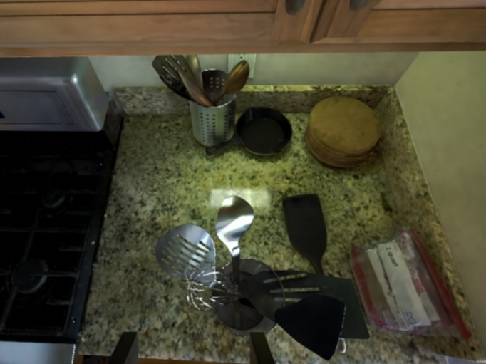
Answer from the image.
Please report the distance between the fingertips and the slotted metal utensil at <187, 233>. I need it in cm. Number only.

31.4

Please report the distance between the fingertips and the dark spatula at <318, 325>. I need it in cm. Number only.

32.5

Please report the distance between the fingertips and the metal whisk at <190, 281>. I need it in cm. Number only.

27.7

Please report the distance between the fingertips and the spot at pixel <23, 8>. I need it in cm. Number only.

29.8

Please report the distance between the fingertips and the spot at pixel <79, 29>. I need it in cm. Number only.

27.4

